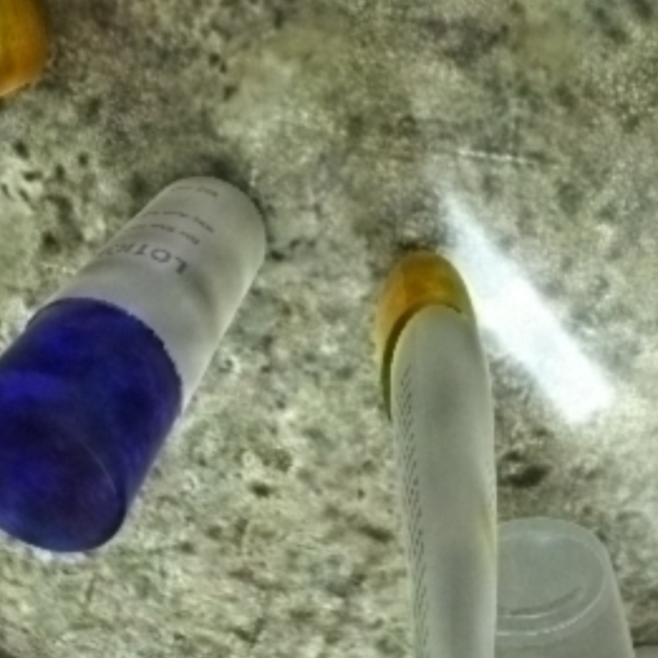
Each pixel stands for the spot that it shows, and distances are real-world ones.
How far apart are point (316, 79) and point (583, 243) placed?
0.09m

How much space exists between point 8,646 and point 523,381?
289 mm

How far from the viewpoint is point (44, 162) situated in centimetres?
22.5

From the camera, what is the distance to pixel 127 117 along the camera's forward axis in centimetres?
21.5

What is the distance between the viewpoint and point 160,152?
0.22 metres

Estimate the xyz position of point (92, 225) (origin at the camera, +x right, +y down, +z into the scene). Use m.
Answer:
(-0.075, -0.031, 0.232)

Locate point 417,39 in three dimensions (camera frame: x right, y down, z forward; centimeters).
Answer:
(2.3, -7.8, 19.5)

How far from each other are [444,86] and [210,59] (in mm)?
66

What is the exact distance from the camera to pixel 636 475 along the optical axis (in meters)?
0.25

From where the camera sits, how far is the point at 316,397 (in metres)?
0.25

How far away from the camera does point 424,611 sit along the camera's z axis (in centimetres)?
10.6

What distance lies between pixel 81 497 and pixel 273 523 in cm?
16.2

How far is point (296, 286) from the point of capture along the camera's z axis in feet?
0.77

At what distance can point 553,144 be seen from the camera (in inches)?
8.01
